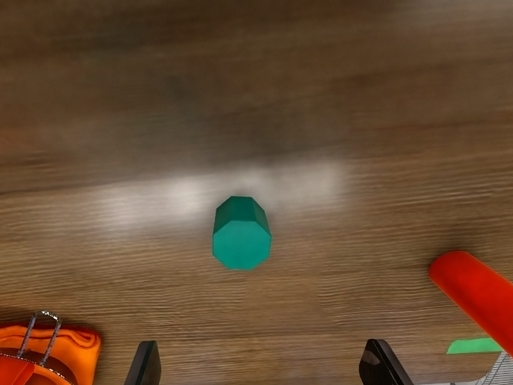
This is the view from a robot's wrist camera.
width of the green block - 3.6 centimeters
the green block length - 5.2 centimeters
